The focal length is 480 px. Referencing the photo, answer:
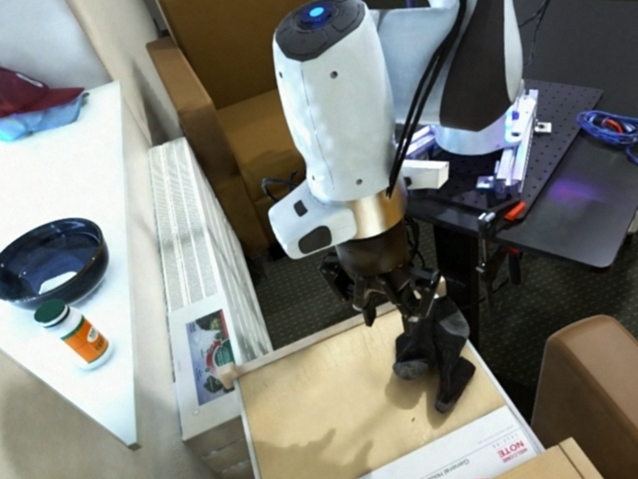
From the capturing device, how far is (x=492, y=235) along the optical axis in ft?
2.523

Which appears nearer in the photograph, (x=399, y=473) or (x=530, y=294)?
(x=399, y=473)

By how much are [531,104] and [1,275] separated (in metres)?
0.982

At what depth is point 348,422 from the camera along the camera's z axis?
2.097ft

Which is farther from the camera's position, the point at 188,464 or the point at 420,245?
the point at 420,245

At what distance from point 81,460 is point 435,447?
1.287 feet

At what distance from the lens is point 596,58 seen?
1116mm

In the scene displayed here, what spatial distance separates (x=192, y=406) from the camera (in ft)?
2.737

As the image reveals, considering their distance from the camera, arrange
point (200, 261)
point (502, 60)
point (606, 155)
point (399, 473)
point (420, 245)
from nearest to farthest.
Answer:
point (502, 60)
point (399, 473)
point (606, 155)
point (200, 261)
point (420, 245)

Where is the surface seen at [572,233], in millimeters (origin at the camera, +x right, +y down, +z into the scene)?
(411, -11, 736)

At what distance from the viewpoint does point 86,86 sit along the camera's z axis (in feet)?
5.111

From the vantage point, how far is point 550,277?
1.575 metres

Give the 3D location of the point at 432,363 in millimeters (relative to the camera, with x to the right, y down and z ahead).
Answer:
(154, 168, 624)

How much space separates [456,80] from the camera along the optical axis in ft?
1.258

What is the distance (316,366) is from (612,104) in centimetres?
81.9

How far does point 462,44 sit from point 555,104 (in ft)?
2.429

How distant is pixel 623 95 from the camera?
981 millimetres
